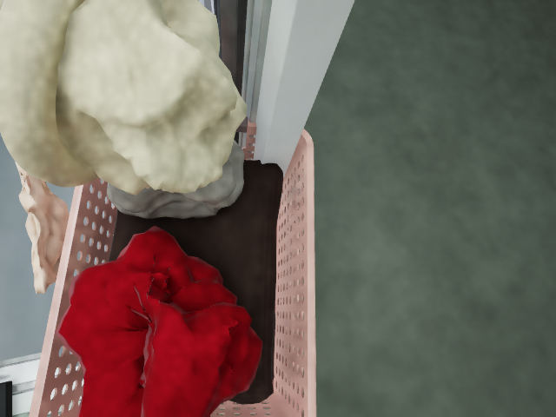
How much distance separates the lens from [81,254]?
292 mm

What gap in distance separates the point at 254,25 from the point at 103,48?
12.6 cm

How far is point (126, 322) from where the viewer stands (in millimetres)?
208

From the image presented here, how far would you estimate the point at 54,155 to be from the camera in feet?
0.527

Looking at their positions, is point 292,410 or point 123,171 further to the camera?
point 292,410

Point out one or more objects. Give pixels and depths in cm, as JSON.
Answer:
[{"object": "red garment", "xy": [162, 297], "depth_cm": 21.3}]

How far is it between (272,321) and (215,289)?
0.276ft

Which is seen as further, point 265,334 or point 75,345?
point 265,334

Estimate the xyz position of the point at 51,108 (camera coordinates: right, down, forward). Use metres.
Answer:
(-0.095, -0.042, 0.145)

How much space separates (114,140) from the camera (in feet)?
0.502

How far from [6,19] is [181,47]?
0.194 ft

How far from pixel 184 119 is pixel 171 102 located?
2.1cm

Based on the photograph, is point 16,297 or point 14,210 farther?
point 14,210

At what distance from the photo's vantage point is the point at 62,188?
43.2 centimetres

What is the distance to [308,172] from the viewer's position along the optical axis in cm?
31.9

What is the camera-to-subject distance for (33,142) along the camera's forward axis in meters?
0.147

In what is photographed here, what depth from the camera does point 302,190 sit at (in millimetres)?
334

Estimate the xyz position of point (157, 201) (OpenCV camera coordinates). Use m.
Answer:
(-0.094, -0.006, 0.270)
